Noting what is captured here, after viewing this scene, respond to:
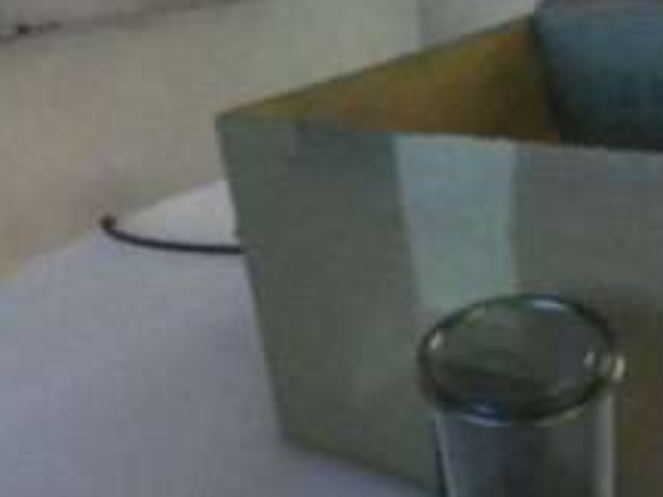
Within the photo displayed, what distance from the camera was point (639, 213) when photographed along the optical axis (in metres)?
0.264

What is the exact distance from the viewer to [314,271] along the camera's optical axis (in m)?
0.444

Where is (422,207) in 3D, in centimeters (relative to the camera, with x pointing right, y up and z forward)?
(5.4, 2.3, 35.7)

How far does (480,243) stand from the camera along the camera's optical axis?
1.109ft

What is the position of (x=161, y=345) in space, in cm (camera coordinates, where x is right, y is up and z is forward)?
(-16.6, -10.6, 75.0)

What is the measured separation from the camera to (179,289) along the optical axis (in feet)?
2.859

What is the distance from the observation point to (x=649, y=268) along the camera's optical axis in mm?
271

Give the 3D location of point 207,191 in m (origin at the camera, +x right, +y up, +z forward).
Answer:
(-0.196, 0.096, 1.235)

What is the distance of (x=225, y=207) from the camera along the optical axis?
1138mm

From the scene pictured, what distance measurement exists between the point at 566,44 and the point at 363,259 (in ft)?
1.516

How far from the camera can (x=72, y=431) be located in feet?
2.098

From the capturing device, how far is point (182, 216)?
3.720ft

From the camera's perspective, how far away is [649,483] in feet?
1.038
